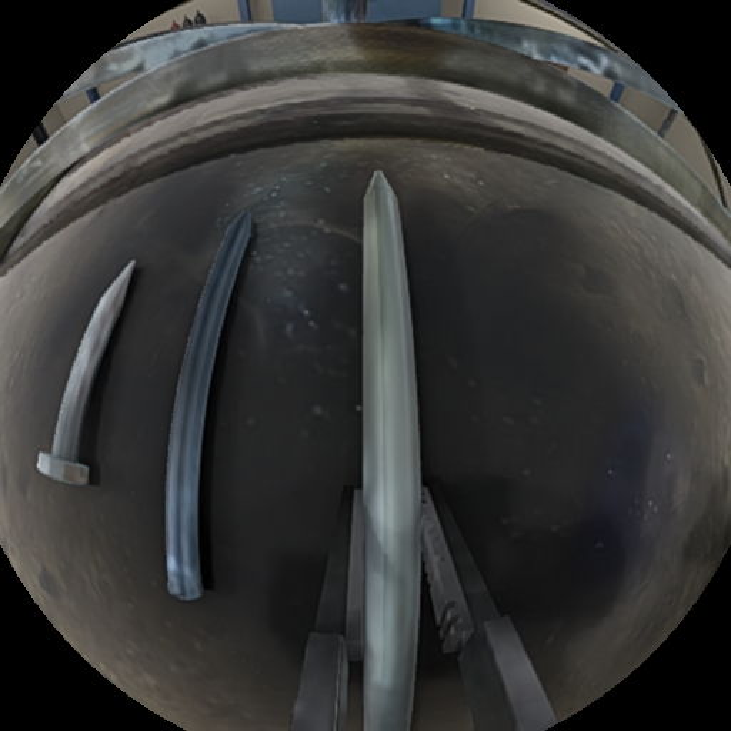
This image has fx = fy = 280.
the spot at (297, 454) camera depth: 11.0 cm
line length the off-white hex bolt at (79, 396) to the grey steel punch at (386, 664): 19.3 cm
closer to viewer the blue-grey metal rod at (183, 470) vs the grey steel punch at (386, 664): the grey steel punch
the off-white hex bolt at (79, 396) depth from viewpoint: 10.0 cm
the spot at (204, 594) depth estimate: 8.3 cm
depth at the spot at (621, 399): 11.6 cm
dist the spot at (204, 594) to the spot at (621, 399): 24.4 cm
